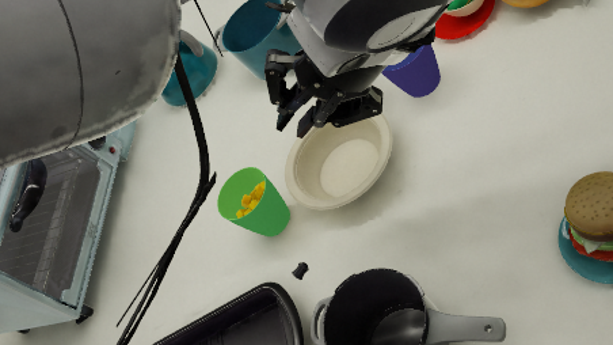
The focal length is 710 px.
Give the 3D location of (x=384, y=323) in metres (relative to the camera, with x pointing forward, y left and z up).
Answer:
(0.801, -0.088, -0.170)

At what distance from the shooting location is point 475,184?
83.4 centimetres

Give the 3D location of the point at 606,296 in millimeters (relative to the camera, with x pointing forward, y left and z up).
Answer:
(690, -291, -120)

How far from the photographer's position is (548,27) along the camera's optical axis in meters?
0.892

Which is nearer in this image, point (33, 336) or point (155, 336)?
point (155, 336)

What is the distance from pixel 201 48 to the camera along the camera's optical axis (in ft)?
3.924

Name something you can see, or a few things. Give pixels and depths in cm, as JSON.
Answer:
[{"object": "black saucepan", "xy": [399, 314], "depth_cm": 79.7}, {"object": "green cup", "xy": [270, 212], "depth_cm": 91.6}, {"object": "toy hamburger", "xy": [594, 190], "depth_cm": 67.4}, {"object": "toy food", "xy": [609, 237], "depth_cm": 66.8}]

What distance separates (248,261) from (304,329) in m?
0.147

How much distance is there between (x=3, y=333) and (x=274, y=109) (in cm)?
58.9

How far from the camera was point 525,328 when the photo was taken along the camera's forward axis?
28.24 inches

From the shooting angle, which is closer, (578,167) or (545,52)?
(578,167)

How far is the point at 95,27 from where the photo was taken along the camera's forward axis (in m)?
0.321

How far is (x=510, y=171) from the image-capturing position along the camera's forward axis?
0.817 meters

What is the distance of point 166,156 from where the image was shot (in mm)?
1184

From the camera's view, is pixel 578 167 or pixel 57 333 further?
pixel 57 333

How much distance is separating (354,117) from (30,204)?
503 mm

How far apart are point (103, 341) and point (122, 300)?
64mm

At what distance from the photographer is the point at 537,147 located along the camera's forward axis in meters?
0.815
